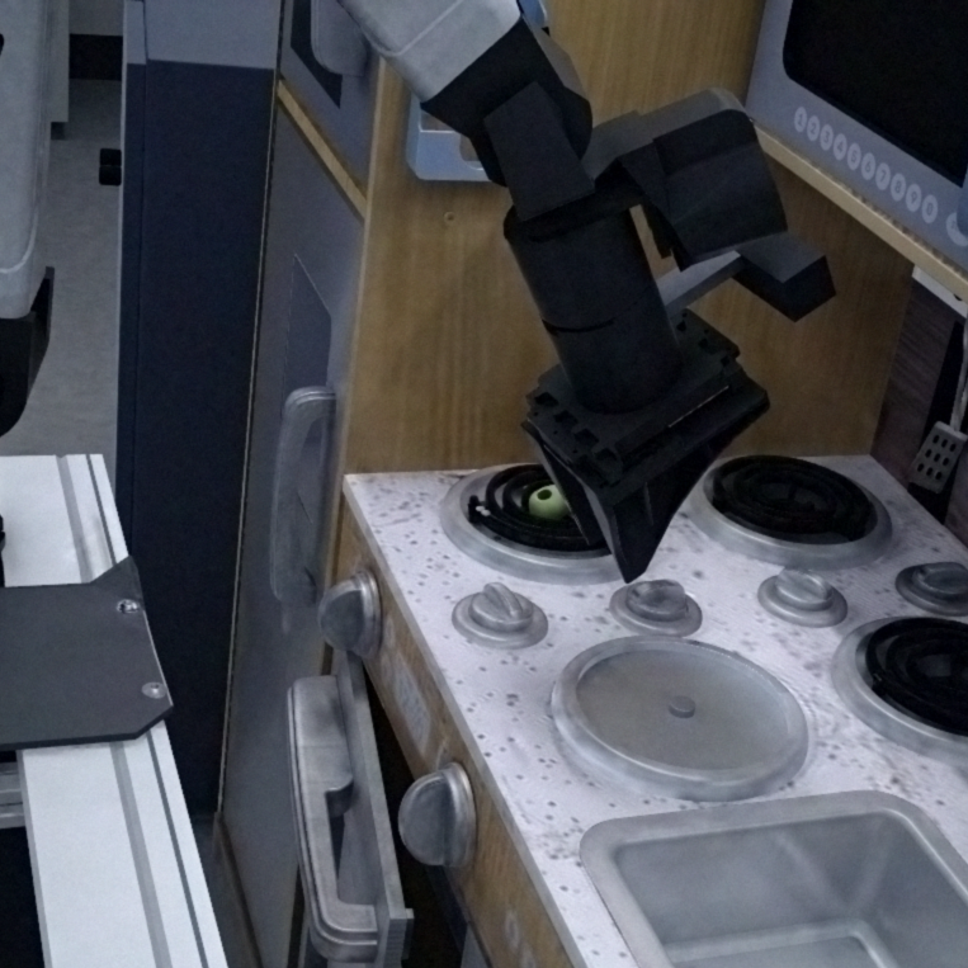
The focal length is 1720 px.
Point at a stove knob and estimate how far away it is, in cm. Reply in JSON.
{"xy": [808, 598], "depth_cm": 100.8}
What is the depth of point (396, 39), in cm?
71.6
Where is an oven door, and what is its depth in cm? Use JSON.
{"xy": [359, 926], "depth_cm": 91.9}
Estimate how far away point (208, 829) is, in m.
1.71
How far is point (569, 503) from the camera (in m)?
0.90
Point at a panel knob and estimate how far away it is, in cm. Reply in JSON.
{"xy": [430, 799], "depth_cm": 88.5}
